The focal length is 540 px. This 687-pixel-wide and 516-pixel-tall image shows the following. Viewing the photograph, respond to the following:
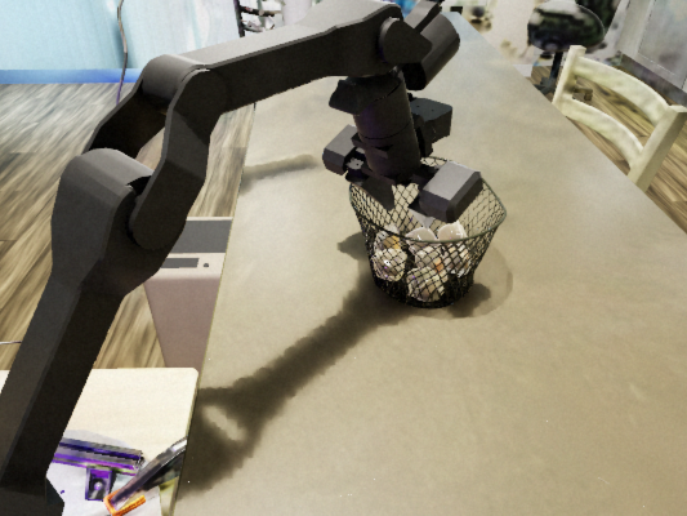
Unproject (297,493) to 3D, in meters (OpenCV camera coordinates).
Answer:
(-0.038, 0.194, 0.442)

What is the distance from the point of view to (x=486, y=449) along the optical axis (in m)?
0.479

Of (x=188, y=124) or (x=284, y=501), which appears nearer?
(x=188, y=124)

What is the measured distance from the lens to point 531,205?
82.2cm

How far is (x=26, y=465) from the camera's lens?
35.9cm

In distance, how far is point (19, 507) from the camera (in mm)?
360

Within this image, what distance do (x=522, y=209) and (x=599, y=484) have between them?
44.7cm

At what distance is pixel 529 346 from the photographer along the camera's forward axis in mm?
583

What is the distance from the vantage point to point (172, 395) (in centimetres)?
67.0

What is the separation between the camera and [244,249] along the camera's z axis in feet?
2.362

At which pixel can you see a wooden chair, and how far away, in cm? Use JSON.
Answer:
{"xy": [670, 129], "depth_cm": 102.8}

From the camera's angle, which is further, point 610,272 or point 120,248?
point 610,272

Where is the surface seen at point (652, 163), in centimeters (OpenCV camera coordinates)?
(61.0, -18.7, 107.6)

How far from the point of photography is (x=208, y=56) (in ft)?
1.179

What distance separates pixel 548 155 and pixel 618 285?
368mm

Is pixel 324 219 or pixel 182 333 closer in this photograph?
pixel 324 219

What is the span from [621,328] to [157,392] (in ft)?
1.827

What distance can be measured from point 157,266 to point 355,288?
332 millimetres

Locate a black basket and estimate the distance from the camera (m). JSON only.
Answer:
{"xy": [378, 280], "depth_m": 0.654}
